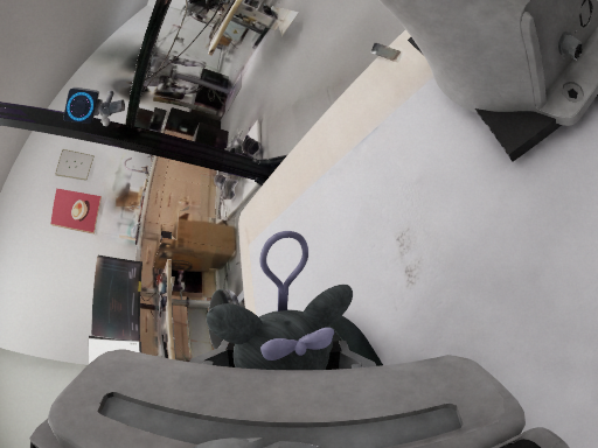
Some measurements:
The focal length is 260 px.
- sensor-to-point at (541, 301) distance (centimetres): 11.2
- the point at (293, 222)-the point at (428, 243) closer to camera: point at (428, 243)
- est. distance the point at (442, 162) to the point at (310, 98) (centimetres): 162.0
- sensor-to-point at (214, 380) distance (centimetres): 9.7
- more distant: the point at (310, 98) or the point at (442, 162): point at (310, 98)
